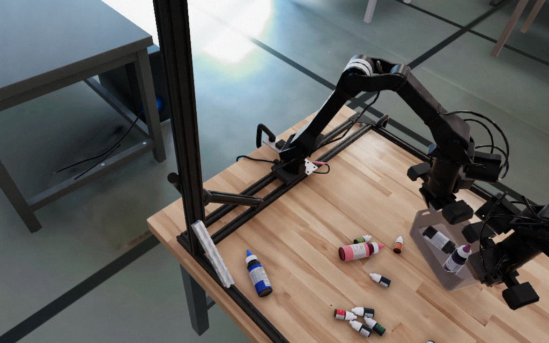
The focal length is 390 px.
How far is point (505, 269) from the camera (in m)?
0.767
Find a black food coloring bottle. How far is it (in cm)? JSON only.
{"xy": [446, 246], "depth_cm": 97.1}
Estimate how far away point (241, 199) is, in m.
0.921
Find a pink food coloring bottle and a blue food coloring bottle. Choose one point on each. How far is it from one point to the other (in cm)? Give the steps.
Pink food coloring bottle: pixel (361, 248), depth ≈ 95.0 cm
Blue food coloring bottle: pixel (260, 281), depth ≈ 86.9 cm
Difference across the image ≈ 25.1 cm
Depth difference = 95.0 − 86.9 = 8.1 cm
Total distance = √(difference across the image² + depth difference²) = √(25.1² + 8.1²) = 26.4 cm
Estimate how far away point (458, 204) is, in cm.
89.5
